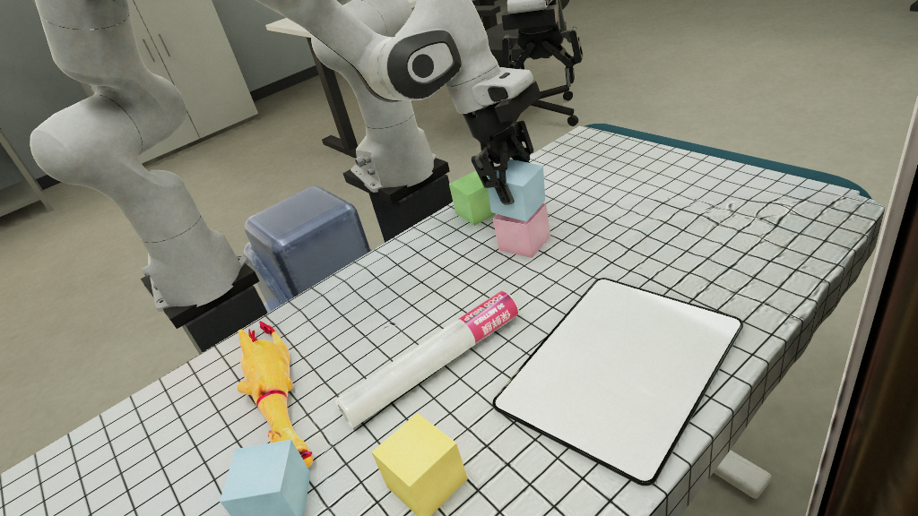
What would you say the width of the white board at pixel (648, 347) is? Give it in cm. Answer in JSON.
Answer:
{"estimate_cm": 22.8}
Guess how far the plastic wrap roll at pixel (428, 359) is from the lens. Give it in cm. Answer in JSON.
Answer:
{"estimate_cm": 82.7}
